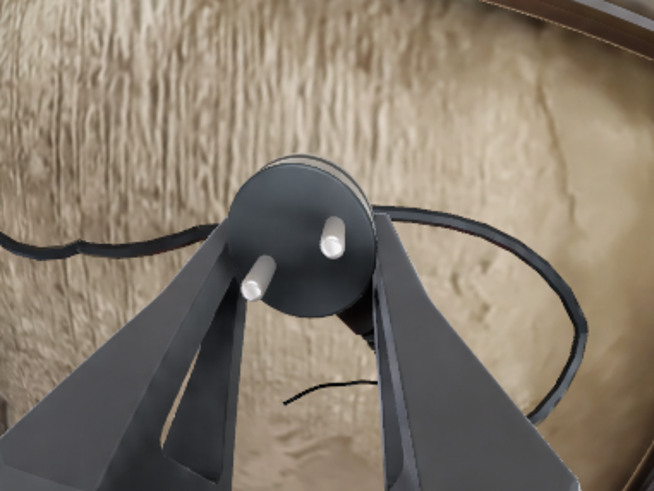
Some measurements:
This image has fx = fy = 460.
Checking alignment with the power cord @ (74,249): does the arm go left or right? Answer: left
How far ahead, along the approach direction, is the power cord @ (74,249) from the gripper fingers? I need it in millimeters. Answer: approximately 22 millimetres
